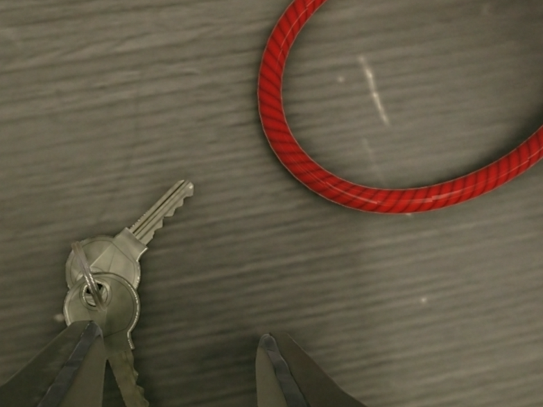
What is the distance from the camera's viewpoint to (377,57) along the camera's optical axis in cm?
17.6

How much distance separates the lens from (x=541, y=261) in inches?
6.86

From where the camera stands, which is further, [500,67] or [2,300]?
[500,67]

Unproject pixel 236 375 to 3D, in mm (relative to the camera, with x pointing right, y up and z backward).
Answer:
(-7, -37, -162)

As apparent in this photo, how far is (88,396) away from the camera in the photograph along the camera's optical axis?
0.416 ft

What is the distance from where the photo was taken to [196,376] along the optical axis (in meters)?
0.161

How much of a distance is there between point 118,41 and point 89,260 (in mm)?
49

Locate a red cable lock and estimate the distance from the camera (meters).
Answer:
(272, 65), 0.167 meters

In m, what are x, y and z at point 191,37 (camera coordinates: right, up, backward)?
(-0.018, 0.037, -0.171)

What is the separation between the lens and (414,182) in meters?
0.173

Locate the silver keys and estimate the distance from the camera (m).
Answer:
(116, 291), 0.157 m

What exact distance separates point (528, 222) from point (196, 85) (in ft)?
0.266

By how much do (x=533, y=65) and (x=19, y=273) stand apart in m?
0.126

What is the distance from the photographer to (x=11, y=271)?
159 mm

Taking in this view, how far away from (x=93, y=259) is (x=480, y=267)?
0.279 feet

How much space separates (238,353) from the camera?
0.533 ft

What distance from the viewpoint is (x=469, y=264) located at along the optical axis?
172mm
